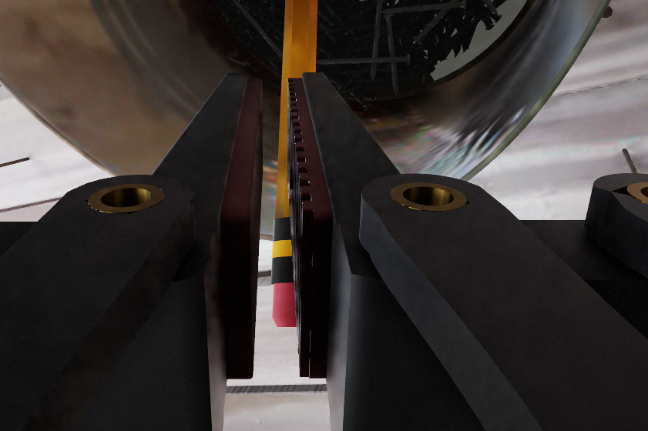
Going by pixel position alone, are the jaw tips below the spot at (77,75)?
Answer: yes
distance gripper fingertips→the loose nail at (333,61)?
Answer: 12.0 cm
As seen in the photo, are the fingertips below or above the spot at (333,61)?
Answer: below
